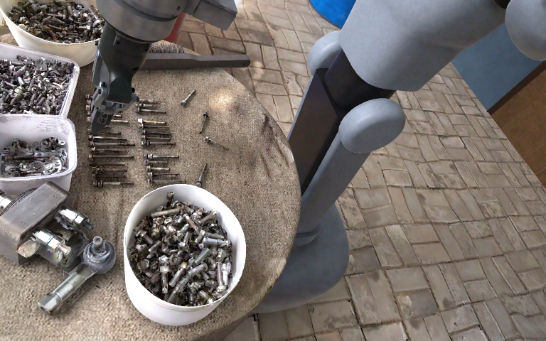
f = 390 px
How far does the camera sit from the steel valve block at column 23, row 237? I need it in millimetres.
422 millimetres
Give me the depth of the grey wire brush at column 161, row 60. I need it in millimetres.
707 millimetres
Compared to the spot at pixel column 185, row 227, how much farther from the lens is the spot at pixel column 104, row 157? I need it in millimetres.
98 millimetres
What's the as-the-crow-flies distance from the steel valve block at column 23, row 237 to the grey wire brush at column 161, row 60? I need it in millimetres.
401 millimetres
Estimate the camera's range to the spot at pixel column 25, row 180. I need it in millimetres.
455 millimetres
Range to the spot at pixel column 17, row 217? I need it in millimetres.
422 millimetres
What's the z-distance of the spot at pixel column 341, row 176 from the camera? I need it in millimetres.
1024 millimetres
